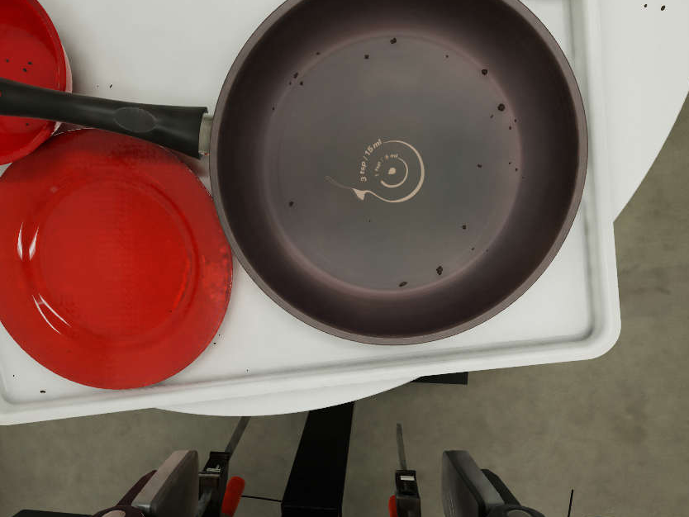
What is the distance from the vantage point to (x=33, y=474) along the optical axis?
1324 mm

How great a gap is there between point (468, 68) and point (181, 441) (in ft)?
3.999

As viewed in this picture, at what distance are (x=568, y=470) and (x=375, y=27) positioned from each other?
122.6 cm

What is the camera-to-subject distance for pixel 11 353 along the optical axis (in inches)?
19.78

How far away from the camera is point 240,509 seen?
1.299m

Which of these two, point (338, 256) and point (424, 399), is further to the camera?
point (424, 399)

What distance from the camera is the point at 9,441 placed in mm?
1315

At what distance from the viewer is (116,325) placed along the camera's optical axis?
487 mm

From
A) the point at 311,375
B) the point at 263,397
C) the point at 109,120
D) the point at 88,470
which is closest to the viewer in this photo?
the point at 109,120

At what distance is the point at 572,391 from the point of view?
3.947 feet

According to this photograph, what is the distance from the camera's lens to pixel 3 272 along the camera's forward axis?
472 mm

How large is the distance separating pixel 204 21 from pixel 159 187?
0.524ft

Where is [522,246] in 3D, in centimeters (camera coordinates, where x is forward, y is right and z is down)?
(43.5, 16.0, -1.0)

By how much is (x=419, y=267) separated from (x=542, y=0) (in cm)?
25.6

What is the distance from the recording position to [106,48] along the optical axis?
0.456 metres

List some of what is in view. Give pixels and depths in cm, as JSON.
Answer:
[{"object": "dark frying pan", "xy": [376, 176], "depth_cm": 45.3}]

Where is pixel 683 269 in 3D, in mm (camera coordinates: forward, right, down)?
(1151, 800, 28)
